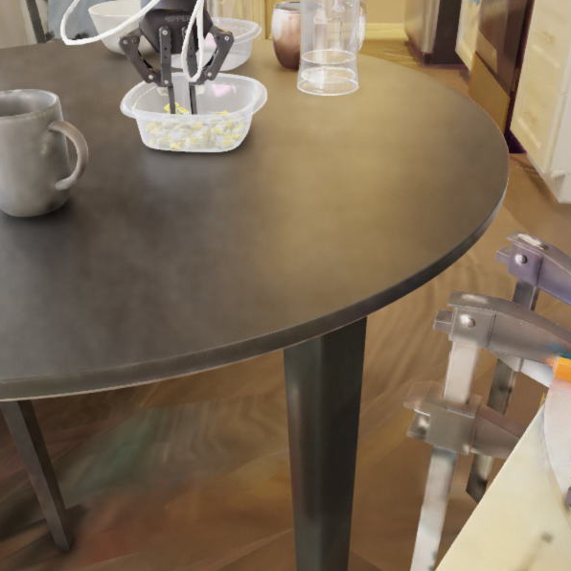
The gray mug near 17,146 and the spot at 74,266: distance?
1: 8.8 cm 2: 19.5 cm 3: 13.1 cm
3
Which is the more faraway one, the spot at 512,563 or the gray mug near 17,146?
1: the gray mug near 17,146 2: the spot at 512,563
1
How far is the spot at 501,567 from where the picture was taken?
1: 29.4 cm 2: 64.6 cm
1
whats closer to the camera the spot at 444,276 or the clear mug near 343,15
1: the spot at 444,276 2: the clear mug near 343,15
2
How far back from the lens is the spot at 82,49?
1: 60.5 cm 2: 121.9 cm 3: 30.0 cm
2
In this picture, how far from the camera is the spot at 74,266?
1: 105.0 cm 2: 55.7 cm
2
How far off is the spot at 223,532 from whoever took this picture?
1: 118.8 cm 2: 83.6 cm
1
